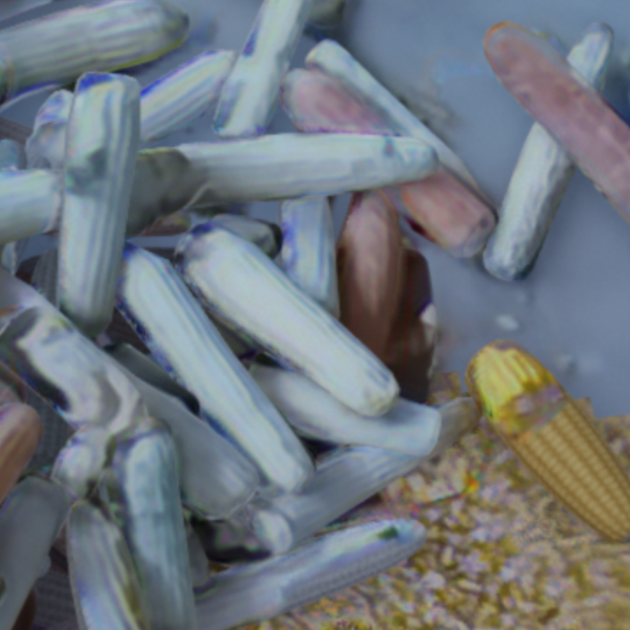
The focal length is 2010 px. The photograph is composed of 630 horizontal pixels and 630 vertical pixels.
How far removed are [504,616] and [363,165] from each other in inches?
12.05

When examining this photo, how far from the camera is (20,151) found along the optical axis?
125.2 centimetres

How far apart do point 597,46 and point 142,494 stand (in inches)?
19.40

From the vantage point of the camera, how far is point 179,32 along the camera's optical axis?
138.6cm

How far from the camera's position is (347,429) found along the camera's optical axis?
1.202 metres

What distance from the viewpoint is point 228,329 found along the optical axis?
1236mm

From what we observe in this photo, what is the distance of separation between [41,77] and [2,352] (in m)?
0.290

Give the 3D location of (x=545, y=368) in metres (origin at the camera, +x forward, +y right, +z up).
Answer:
(1.263, 0.145, -0.034)

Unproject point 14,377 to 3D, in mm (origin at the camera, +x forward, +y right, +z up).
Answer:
(1150, -170, -35)

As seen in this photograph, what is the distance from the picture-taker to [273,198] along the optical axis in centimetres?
129.8

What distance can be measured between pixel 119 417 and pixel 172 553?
8.0 cm

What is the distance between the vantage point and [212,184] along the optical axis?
1281 millimetres

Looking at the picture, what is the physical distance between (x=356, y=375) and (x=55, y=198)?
8.15 inches

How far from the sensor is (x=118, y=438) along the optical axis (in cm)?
111.3

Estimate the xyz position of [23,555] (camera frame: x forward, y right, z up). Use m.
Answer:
(1.074, -0.154, -0.127)

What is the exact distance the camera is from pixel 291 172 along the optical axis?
1285 millimetres

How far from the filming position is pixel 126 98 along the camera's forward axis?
3.863ft
